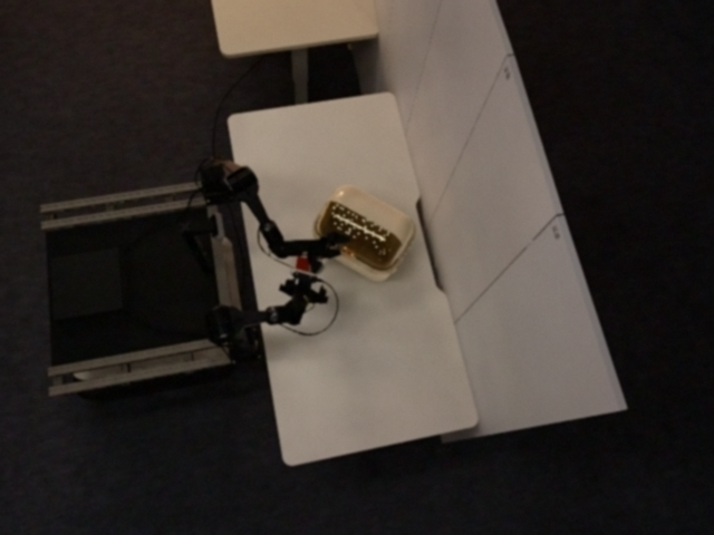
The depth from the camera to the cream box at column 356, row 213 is 2.12 m.
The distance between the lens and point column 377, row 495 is 2.78 m.
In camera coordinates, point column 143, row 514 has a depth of 2.70 m.
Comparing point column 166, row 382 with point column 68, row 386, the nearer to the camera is point column 68, row 386.
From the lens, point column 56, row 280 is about 2.14 m away.
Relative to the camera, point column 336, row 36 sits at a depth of 2.65 m.
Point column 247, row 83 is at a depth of 3.42 m.
